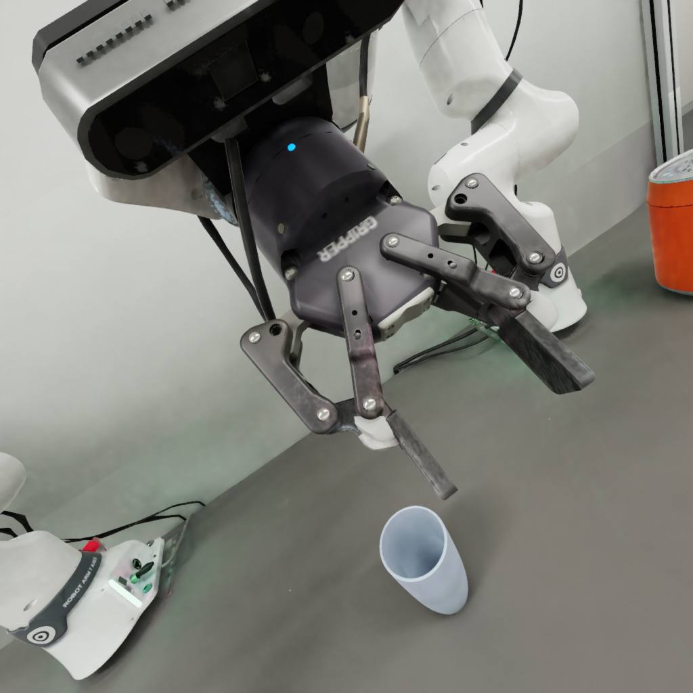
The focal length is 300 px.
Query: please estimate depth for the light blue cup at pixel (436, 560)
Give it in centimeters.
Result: 38.5 centimeters.
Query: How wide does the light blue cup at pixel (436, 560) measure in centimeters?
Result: 7.3 centimeters.
